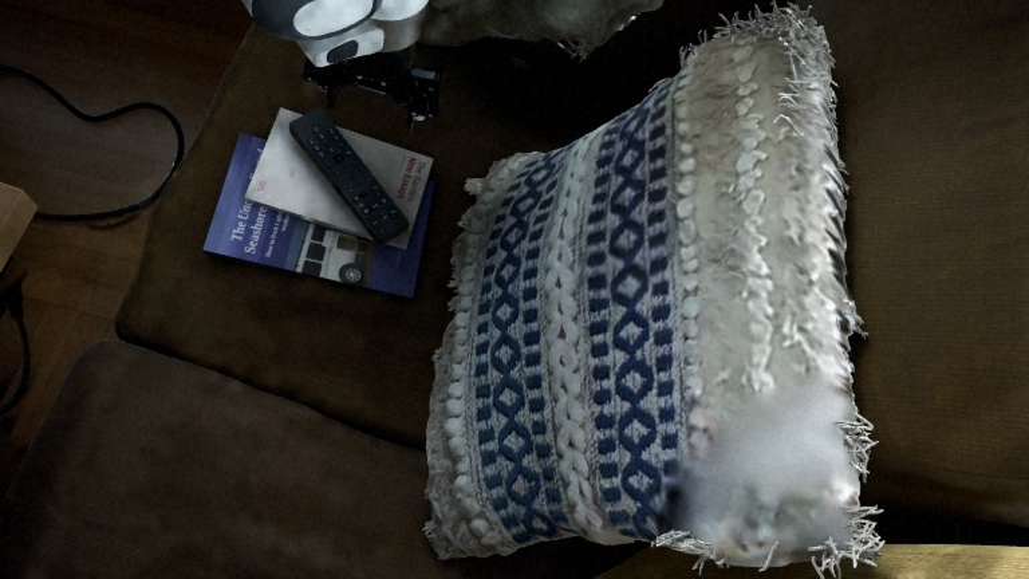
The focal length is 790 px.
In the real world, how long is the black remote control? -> 176 mm
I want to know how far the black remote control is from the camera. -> 895 mm
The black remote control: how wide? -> 46 mm
